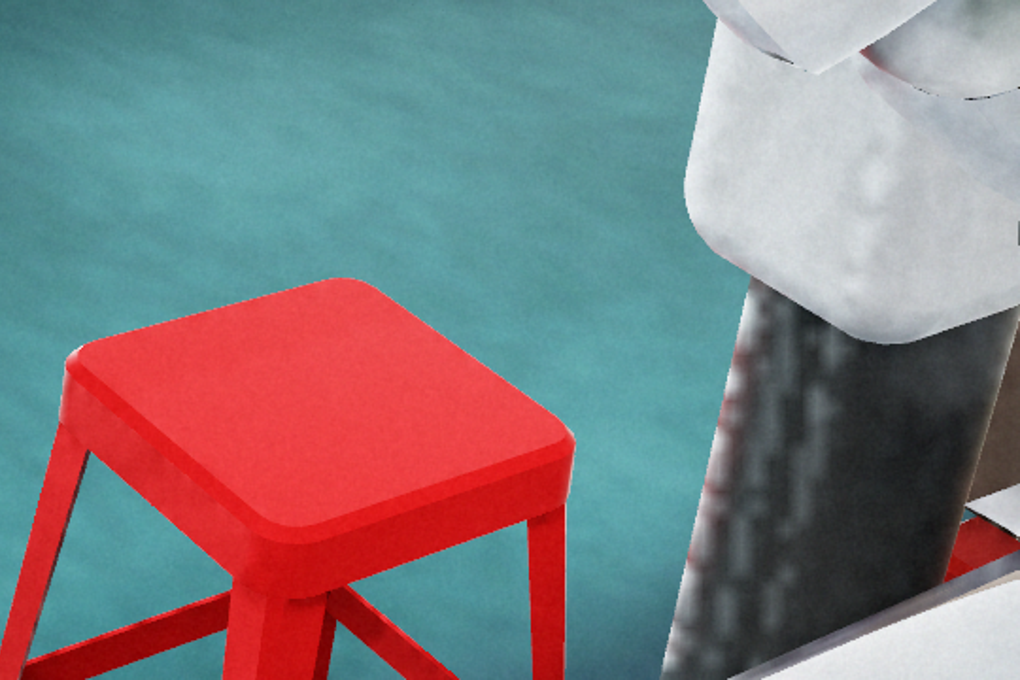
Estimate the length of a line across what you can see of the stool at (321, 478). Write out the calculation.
Actual span ≈ 37.6 cm
Edges: (45, 478), (572, 478)
Span in the image = 572 − 45 = 527 px
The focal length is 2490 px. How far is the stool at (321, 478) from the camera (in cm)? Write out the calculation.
Distance = focal length × actual span / span in the image = 2490 × 37.6 / 527 = 177.7 cm
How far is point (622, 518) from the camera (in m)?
2.469
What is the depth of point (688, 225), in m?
3.068
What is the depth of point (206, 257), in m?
2.830
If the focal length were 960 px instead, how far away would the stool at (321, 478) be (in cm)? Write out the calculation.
Distance = focal length × actual span / span in the image = 960 × 37.6 / 527 = 68.5 cm
